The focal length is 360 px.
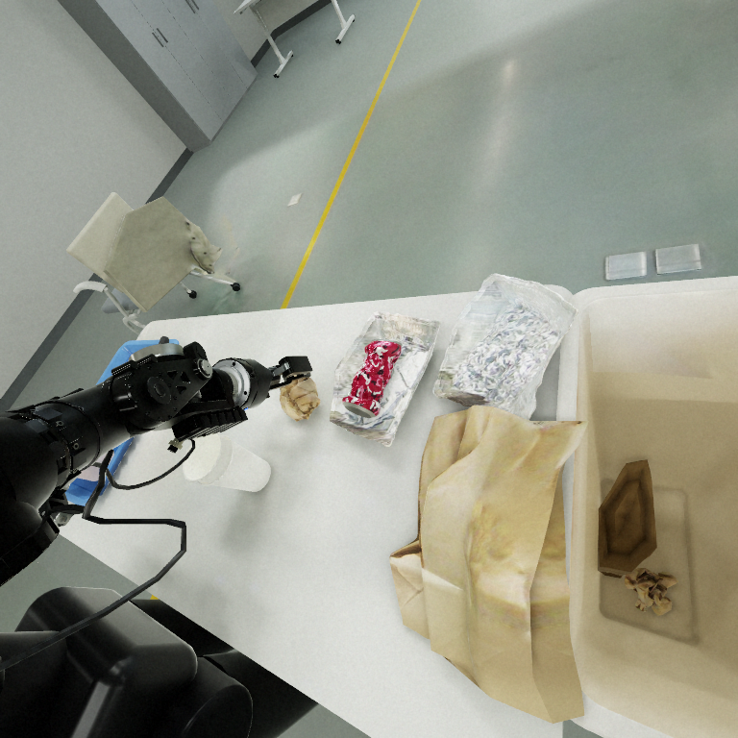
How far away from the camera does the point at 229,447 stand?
547 mm

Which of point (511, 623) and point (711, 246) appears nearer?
point (511, 623)

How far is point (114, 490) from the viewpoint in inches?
31.67

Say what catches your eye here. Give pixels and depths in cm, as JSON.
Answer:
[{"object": "red can", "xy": [366, 383], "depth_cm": 55.9}, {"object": "white paper cup", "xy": [248, 475], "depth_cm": 57.5}, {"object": "silver foil bag", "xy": [497, 329], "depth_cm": 55.3}, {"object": "chair", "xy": [139, 275], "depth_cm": 194.2}, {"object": "crumpled brown paper", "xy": [657, 583], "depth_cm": 84.7}, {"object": "brown paper bag", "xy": [507, 549], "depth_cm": 34.2}]

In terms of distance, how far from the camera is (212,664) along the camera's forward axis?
1.627 ft

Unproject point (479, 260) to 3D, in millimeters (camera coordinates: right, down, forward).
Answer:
(507, -494, 1641)

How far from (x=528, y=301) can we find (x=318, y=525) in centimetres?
45.2

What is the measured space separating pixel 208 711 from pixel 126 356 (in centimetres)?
96.6

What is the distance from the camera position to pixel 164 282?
6.752ft

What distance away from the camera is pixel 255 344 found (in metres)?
0.830

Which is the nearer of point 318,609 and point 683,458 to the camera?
point 318,609

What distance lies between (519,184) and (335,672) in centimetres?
200.3

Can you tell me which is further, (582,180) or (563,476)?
(582,180)

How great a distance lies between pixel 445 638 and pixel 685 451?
715 millimetres

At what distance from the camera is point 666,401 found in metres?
0.629

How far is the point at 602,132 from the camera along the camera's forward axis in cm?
168.2

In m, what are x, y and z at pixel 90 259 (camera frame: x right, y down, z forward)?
(-1.412, -0.554, 1.822)

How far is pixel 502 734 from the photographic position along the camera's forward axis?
1.119ft
